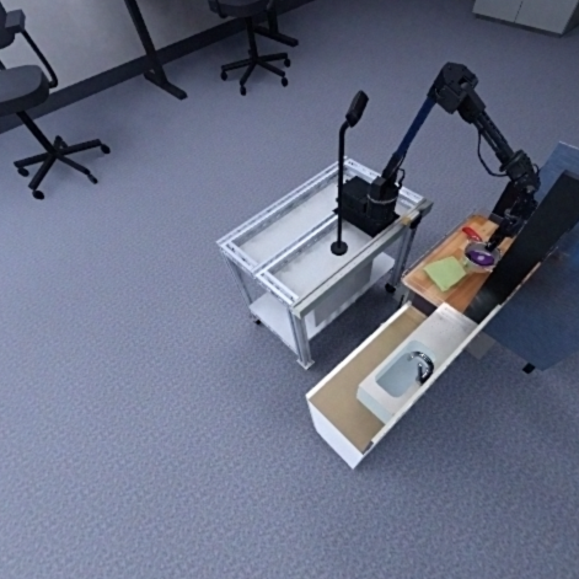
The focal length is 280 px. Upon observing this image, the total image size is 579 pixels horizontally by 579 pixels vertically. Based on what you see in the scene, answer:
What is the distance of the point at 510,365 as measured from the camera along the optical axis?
1.098 m

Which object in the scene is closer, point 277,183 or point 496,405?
point 496,405

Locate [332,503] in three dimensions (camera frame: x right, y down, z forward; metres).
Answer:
(0.159, 0.790, 0.856)

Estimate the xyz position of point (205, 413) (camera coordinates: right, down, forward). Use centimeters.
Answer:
(-35.5, 55.6, 115.9)

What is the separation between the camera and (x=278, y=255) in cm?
98.5

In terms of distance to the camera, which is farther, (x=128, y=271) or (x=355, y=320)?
(x=128, y=271)

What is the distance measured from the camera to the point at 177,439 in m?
1.102

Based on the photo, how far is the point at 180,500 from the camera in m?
0.943

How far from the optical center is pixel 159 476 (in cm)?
101.5

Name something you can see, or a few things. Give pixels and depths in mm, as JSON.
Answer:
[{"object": "green cloth", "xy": [448, 274], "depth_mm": 817}]

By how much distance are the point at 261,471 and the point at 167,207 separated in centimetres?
177.3

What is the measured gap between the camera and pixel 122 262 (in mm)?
1843

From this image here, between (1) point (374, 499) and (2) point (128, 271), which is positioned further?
(2) point (128, 271)

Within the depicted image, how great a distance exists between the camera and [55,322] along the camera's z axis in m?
1.610

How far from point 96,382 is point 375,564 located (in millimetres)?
1407

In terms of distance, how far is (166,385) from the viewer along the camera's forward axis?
1.276 m

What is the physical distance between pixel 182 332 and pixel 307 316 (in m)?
0.691

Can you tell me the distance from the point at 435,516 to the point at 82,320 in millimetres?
1879
